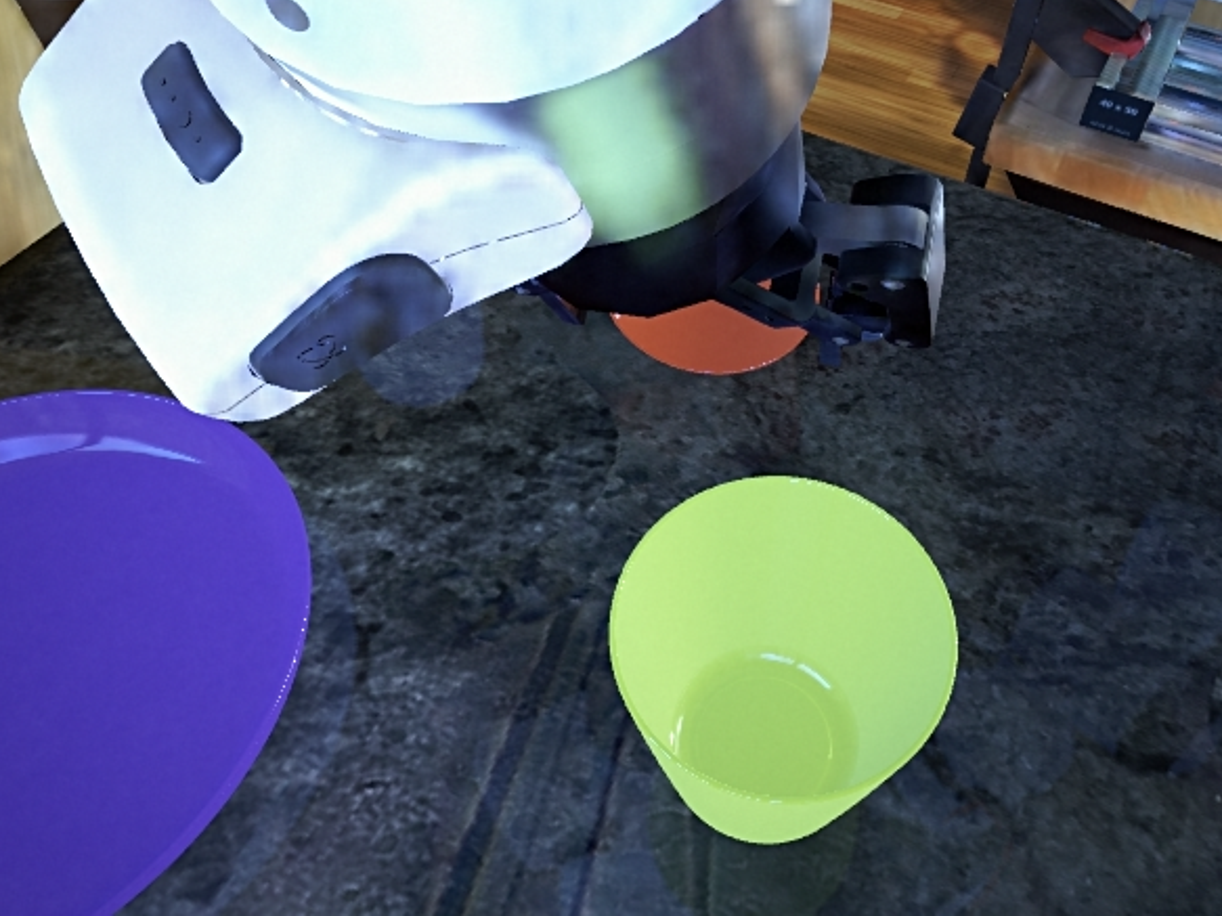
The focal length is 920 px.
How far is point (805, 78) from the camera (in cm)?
14.7
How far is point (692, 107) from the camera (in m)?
0.12
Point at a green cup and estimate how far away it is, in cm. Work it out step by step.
Location: (852, 621)
Endpoints: (687, 500), (877, 785)
Apparent size = sqrt((877 - 687)**2 + (785 - 500)**2) = 343 px
True size ~ 8.6 cm
Distance = focal length * true size / apparent size = 920 * 8.6 / 343 = 23.1 cm
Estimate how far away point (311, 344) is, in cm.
13.7
